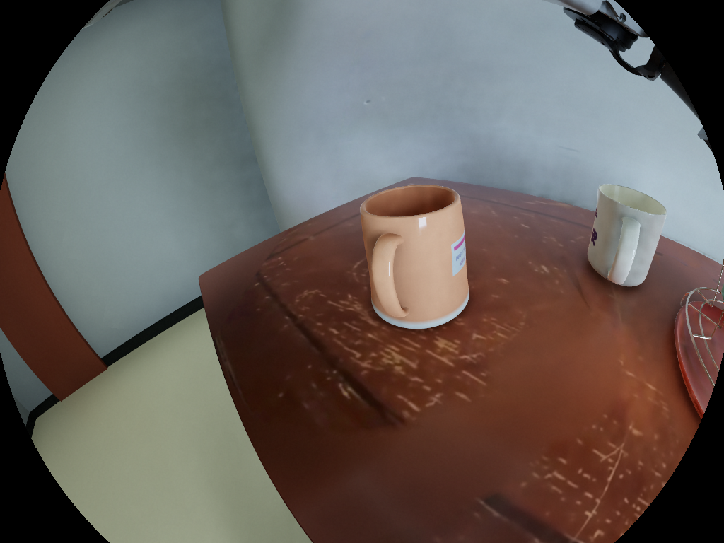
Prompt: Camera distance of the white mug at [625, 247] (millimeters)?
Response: 135 mm

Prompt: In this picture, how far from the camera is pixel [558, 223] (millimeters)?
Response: 309 mm

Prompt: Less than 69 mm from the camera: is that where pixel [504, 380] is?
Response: no

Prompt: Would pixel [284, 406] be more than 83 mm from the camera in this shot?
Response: yes

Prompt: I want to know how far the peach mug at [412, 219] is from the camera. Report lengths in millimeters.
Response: 167 mm

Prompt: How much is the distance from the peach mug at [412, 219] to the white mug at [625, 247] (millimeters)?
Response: 195 mm

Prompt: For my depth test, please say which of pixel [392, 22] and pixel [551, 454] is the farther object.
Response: pixel [392, 22]

